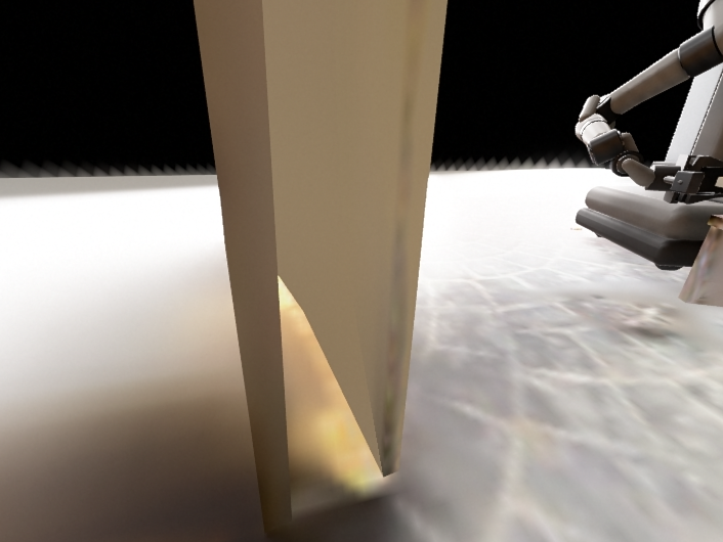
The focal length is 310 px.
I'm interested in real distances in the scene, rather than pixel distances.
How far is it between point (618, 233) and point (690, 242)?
18.9 cm

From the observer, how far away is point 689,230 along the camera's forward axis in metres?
0.719

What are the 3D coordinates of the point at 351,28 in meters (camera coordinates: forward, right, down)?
(0.245, -0.007, -0.188)

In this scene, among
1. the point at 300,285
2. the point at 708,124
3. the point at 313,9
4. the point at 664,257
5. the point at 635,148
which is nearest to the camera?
the point at 313,9

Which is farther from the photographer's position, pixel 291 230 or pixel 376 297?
pixel 291 230

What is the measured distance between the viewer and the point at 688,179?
0.592 m

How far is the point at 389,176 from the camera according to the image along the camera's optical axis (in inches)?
7.99

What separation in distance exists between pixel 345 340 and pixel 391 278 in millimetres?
183

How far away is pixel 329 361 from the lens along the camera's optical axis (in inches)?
17.90

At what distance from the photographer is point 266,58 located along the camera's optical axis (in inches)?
26.32

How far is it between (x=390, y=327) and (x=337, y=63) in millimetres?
251

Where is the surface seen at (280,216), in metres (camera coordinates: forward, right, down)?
(0.715, -0.185, -0.122)

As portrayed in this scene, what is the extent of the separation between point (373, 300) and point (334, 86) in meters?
0.221

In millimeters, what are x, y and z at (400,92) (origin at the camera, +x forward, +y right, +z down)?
(174, 22, -99)

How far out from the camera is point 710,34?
677 mm

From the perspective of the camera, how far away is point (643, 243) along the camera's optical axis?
0.804 metres

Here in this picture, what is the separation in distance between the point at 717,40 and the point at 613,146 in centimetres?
31.6

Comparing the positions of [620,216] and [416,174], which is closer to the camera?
[416,174]

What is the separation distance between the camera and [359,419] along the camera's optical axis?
1.158ft

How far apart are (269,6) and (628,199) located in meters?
1.059

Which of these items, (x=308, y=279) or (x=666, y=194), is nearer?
(x=308, y=279)

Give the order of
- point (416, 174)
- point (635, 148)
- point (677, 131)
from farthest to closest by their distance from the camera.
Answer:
point (677, 131), point (635, 148), point (416, 174)

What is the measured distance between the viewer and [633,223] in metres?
0.875
